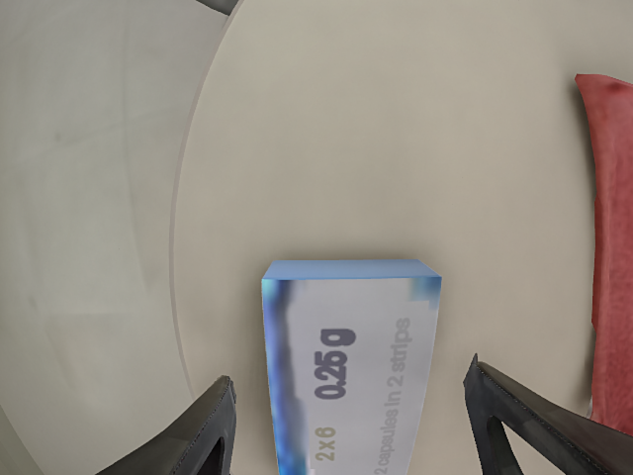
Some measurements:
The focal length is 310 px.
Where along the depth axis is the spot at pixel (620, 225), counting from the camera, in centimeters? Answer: 8.9 centimeters
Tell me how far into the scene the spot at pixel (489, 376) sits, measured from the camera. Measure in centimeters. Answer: 7.8 centimeters
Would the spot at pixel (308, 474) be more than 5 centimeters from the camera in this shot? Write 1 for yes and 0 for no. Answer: 1
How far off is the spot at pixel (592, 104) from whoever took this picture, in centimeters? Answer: 8.0 centimeters
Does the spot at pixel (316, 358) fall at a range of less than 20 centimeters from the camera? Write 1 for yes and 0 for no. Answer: 1
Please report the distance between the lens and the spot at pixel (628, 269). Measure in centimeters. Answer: 9.1 centimeters
